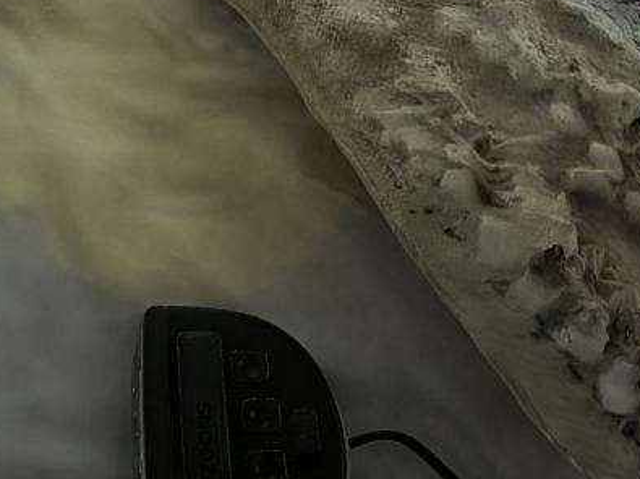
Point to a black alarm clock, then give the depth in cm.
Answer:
(263, 419), 16.8 cm

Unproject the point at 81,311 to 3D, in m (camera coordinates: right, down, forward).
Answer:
(-0.092, 0.029, 0.224)

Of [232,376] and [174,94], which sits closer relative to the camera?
[232,376]

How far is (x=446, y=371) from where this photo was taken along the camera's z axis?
229 mm

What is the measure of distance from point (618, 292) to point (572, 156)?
0.142ft

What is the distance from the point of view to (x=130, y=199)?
25.7cm

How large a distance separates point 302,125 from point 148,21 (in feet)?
0.405

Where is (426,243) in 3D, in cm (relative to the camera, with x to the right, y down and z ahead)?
(3.5, 0.1, 19.6)

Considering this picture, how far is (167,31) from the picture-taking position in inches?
13.24

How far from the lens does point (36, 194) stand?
0.245 meters

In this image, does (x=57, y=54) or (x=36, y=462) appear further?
(x=57, y=54)

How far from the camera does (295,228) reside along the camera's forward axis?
10.04 inches

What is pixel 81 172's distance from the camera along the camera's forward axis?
0.249 m

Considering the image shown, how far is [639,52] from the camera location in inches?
7.86

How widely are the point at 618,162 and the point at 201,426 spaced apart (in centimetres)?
14.4

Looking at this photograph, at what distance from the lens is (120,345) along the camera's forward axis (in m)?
0.220

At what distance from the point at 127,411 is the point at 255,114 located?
161mm
